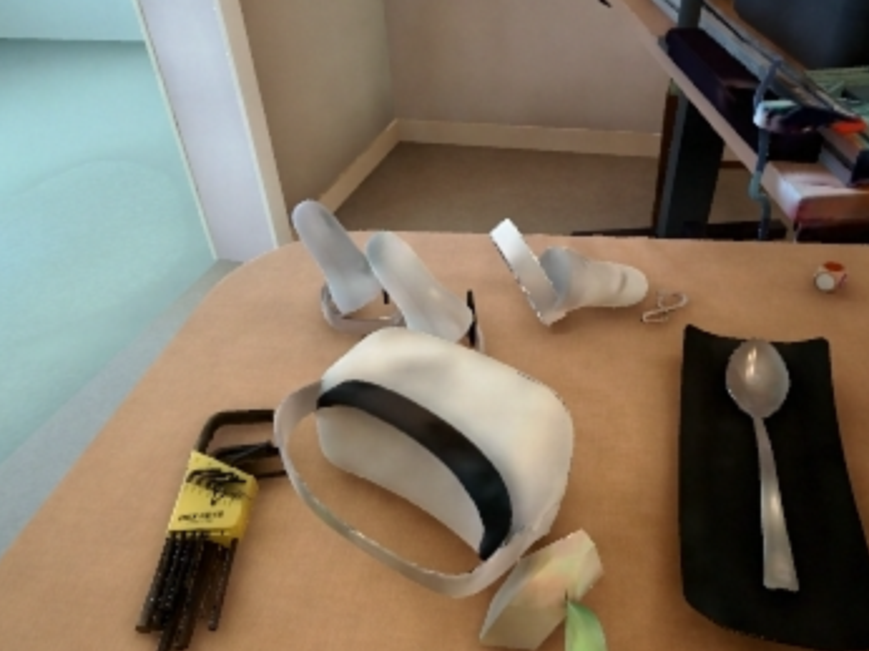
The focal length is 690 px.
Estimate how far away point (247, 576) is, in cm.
42.7
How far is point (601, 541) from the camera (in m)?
0.430
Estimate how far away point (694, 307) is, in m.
0.614
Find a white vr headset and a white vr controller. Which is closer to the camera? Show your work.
White vr headset: pixel (430, 415), depth ≈ 39.2 cm
White vr controller: pixel (616, 285), depth ≈ 58.6 cm
Depths: 39.2 < 58.6
Closer to the camera: white vr headset
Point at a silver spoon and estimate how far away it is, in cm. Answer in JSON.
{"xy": [757, 380], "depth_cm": 50.3}
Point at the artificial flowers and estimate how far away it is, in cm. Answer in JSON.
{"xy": [531, 622], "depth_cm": 37.0}
